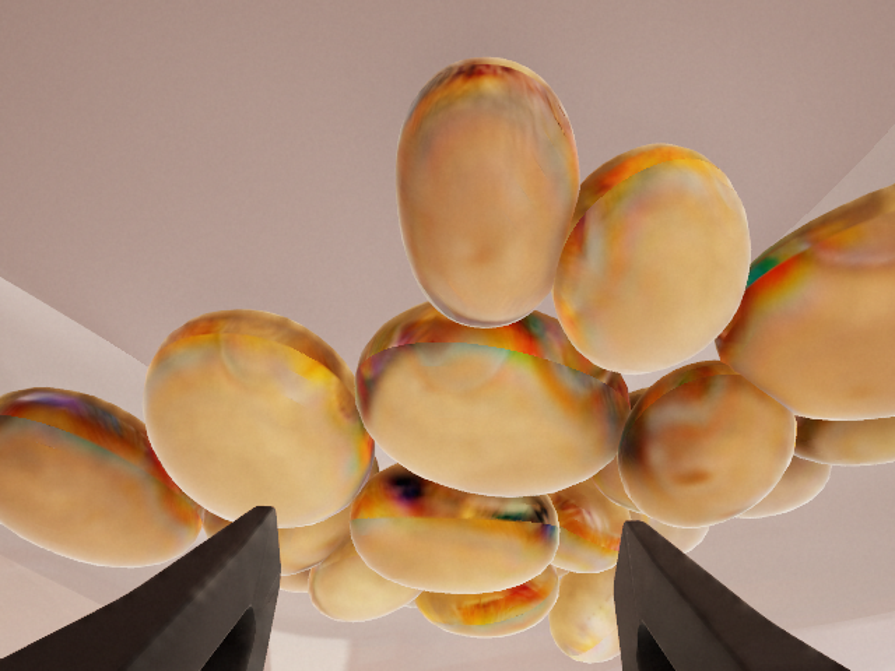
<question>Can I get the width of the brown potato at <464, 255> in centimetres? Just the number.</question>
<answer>3.6</answer>
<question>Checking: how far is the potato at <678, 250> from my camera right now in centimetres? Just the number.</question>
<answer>14.3</answer>
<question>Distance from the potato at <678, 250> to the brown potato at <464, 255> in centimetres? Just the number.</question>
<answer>4.1</answer>
